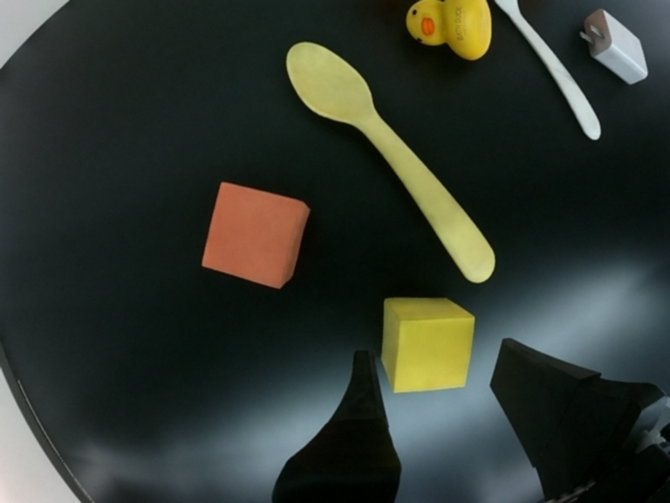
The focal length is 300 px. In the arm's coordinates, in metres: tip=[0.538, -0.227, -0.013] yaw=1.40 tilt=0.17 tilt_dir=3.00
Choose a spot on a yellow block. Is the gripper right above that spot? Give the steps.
Yellow block: at (441, 341)
Where the gripper would land: (430, 361)
Gap right in the image ≈ 0.004 m
Gap up in the image ≈ 0.009 m
Image right, in the arm's axes = (cos(yaw), sin(yaw)) = (cos(1.40), sin(1.40)) = (0.170, 0.985)
Image up, in the arm's axes = (-sin(yaw), cos(yaw)) = (-0.985, 0.170)
Move = gap right × image right + gap up × image up = 0.004 × (0.170, 0.985) + 0.009 × (-0.985, 0.170) = (-0.008, 0.005) m
Goal = tip + move = (0.538, -0.227) + (-0.008, 0.005) = (0.530, -0.222) m
Length of the move = √((-0.008)² + 0.005²) = 0.009 m
Lined up (within 0.02 m)? 0.009 < 0.02, so yes
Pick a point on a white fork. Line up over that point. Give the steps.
White fork: at (553, 62)
Where the gripper would land: (430, 361)
Gap right in the image ≈ 0.105 m
Gap up in the image ≈ 0.172 m
Image right, in the arm's axes = (cos(yaw), sin(yaw)) = (cos(1.40), sin(1.40)) = (0.170, 0.985)
Image up, in the arm's axes = (-sin(yaw), cos(yaw)) = (-0.985, 0.170)
Move = gap right × image right + gap up × image up = 0.105 × (0.170, 0.985) + 0.172 × (-0.985, 0.170) = (-0.152, 0.133) m
Goal = tip + move = (0.538, -0.227) + (-0.152, 0.133) = (0.386, -0.094) m
Length of the move = √((-0.152)² + 0.133²) = 0.202 m
Lined up before the move (within 0.02 m)? 0.202 ≥ 0.02, so no
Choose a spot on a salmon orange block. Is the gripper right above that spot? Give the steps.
Salmon orange block: at (269, 244)
Where the gripper would land: (430, 361)
Gap right in the image ≈ -0.066 m
Gap up in the image ≈ 0.048 m
Image right, in the arm's axes = (cos(yaw), sin(yaw)) = (cos(1.40), sin(1.40)) = (0.170, 0.985)
Image up, in the arm's axes = (-sin(yaw), cos(yaw)) = (-0.985, 0.170)
Move = gap right × image right + gap up × image up = -0.066 × (0.170, 0.985) + 0.048 × (-0.985, 0.170) = (-0.059, -0.057) m
Goal = tip + move = (0.538, -0.227) + (-0.059, -0.057) = (0.479, -0.284) m
Length of the move = √((-0.059)² + (-0.057)²) = 0.082 m
Lined up (within 0.02 m)? 0.082 ≥ 0.02, so no
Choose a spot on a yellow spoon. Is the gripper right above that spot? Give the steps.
Yellow spoon: at (322, 79)
Where the gripper would land: (430, 361)
Gap right in the image ≈ -0.048 m
Gap up in the image ≈ 0.134 m
Image right, in the arm's axes = (cos(yaw), sin(yaw)) = (cos(1.40), sin(1.40)) = (0.170, 0.985)
Image up, in the arm's axes = (-sin(yaw), cos(yaw)) = (-0.985, 0.170)
Move = gap right × image right + gap up × image up = -0.048 × (0.170, 0.985) + 0.134 × (-0.985, 0.170) = (-0.140, -0.025) m
Goal = tip + move = (0.538, -0.227) + (-0.140, -0.025) = (0.398, -0.252) m
Length of the move = √((-0.140)² + (-0.025)²) = 0.142 m
Lined up (within 0.02 m)? 0.142 ≥ 0.02, so no
